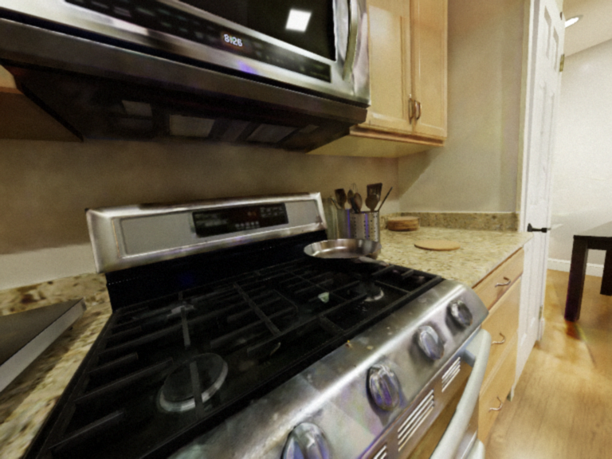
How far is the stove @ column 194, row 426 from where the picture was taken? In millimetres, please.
214 millimeters.

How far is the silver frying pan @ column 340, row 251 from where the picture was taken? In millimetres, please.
821 millimeters.

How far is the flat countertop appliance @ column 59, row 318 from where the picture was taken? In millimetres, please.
416 millimeters.

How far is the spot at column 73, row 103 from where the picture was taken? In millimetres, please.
399 millimeters.

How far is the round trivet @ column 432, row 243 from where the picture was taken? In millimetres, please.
874 millimeters.

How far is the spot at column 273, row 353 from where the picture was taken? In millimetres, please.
374 millimeters.

